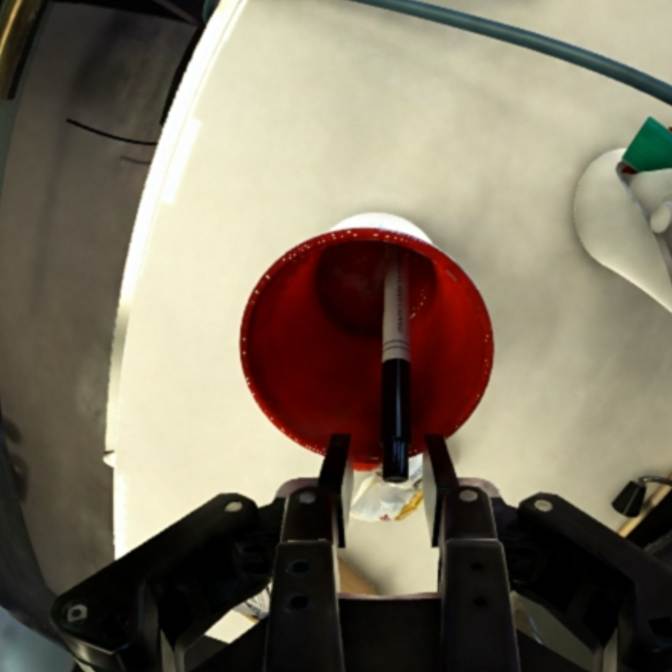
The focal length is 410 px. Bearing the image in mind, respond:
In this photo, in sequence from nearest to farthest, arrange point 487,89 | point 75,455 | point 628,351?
point 487,89, point 628,351, point 75,455

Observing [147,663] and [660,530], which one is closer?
[147,663]

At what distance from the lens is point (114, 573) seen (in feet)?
0.221

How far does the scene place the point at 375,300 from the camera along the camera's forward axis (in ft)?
0.786

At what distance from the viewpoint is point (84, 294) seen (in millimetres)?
1254

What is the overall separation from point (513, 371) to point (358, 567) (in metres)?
0.241

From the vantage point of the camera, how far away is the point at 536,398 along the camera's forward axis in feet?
0.847

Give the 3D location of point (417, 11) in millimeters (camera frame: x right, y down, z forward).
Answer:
(31, -145, 141)

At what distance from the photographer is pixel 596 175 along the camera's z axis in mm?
180

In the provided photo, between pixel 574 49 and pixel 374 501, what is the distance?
28.5cm

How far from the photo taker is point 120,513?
0.365 meters

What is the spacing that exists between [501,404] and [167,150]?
305 millimetres

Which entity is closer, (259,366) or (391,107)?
(259,366)

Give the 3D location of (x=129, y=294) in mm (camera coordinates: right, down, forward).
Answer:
(-177, -37, 323)

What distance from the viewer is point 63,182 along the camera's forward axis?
1105 mm

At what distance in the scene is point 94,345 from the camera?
132.9cm
